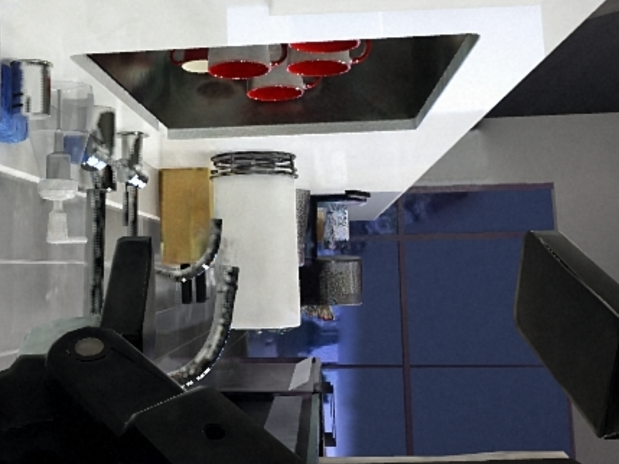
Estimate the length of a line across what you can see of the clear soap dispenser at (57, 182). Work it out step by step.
Physical span: about 18.4 cm
Opposite edges: (54, 243), (63, 80)
Span in the image = sqrt((63 - 54)^2 + (243 - 80)^2) = 163 px
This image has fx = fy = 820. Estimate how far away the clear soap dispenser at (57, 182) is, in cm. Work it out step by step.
Distance from the camera = focal length * physical span / span in the image = 820 * 18.4 / 163 = 92.6 cm
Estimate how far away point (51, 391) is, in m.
0.114
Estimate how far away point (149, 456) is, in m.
0.091
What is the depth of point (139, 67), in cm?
116.4
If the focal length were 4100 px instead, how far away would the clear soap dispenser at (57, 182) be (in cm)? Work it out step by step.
Distance from the camera = focal length * physical span / span in the image = 4100 * 18.4 / 163 = 462.8 cm
